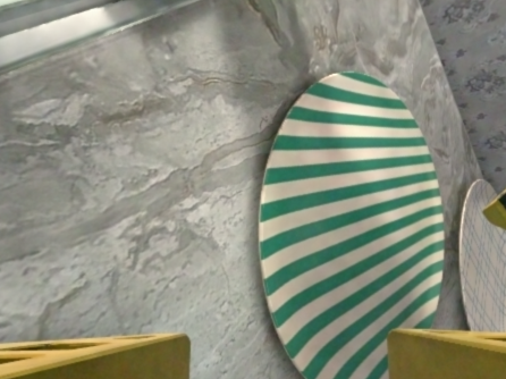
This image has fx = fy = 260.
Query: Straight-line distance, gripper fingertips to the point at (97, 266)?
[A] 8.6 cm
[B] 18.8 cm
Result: A
